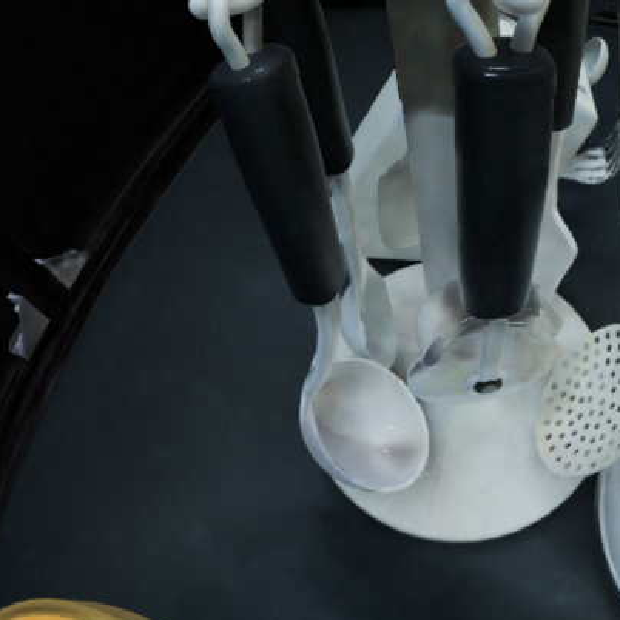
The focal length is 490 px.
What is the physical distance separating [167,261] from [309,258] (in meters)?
0.242

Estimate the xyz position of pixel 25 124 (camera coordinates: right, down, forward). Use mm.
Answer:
(-173, -115, 252)

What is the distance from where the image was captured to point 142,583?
0.203m

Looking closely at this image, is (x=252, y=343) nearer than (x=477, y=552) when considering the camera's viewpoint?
No

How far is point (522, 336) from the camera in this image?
104 millimetres

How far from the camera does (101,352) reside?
0.287 meters

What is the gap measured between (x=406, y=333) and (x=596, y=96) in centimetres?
26.4

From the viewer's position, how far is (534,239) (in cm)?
7.2

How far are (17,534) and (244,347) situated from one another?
0.178 m

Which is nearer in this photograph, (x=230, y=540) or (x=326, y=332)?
(x=326, y=332)

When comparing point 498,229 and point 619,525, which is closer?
point 498,229

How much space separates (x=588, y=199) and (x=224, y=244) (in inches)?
8.89

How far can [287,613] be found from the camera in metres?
0.182

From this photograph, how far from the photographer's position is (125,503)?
0.228 meters

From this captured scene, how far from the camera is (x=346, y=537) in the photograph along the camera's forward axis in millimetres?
194

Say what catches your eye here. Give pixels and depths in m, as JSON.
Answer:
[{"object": "toy ladle", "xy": [349, 424], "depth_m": 0.188}, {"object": "hanging utensil", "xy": [517, 175], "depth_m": 0.060}]

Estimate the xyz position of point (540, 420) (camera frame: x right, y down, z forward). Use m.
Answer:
(0.094, 0.044, 0.182)

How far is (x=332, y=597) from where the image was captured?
18.1 cm
